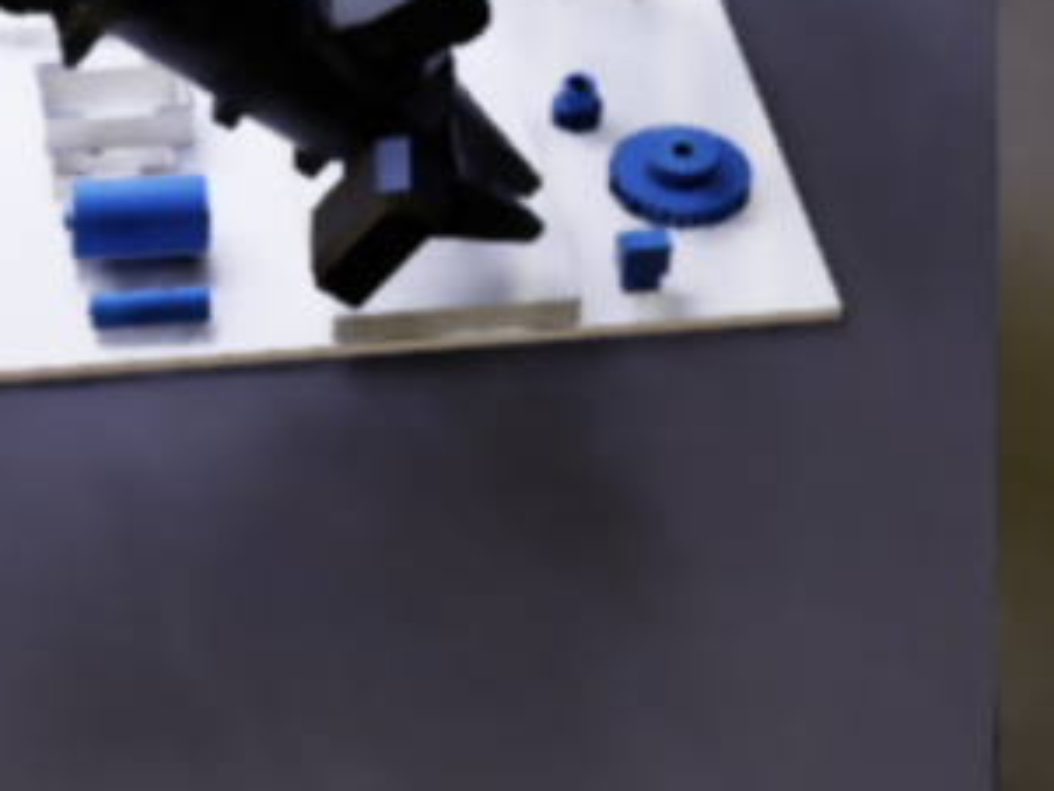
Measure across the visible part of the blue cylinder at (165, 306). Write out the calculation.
Physical span ≈ 5.0 cm
Edge pixels: (88, 312), (209, 303)
Span in the image = √((209 − 88)² + (312 − 303)²) = 121 px
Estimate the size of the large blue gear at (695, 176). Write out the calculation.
Physical span ≈ 6.2 cm
Edge pixels: (609, 176), (752, 176)
Span in the image = 752 − 609 = 143 px
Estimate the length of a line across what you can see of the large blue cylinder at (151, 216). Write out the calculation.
Physical span ≈ 6.2 cm
Edge pixels: (63, 221), (209, 213)
Span in the image = √((209 − 63)² + (221 − 213)²) = 146 px
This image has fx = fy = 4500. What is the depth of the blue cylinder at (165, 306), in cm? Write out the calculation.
Depth = focal length × physical span / span in the image = 4500 × 5.0 / 121 = 186.0 cm
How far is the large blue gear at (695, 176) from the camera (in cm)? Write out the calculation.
Depth = focal length × physical span / span in the image = 4500 × 6.2 / 143 = 195.1 cm
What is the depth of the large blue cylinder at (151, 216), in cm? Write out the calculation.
Depth = focal length × physical span / span in the image = 4500 × 6.2 / 146 = 191.1 cm
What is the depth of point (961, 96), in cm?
202.7
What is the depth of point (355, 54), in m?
1.787
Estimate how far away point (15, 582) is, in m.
1.744
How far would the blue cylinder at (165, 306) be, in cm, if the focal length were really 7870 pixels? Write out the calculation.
Depth = focal length × physical span / span in the image = 7870 × 5.0 / 121 = 325.2 cm
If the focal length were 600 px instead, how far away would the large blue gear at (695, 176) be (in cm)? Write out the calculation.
Depth = focal length × physical span / span in the image = 600 × 6.2 / 143 = 26.0 cm
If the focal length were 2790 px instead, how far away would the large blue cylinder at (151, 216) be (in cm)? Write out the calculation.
Depth = focal length × physical span / span in the image = 2790 × 6.2 / 146 = 118.5 cm
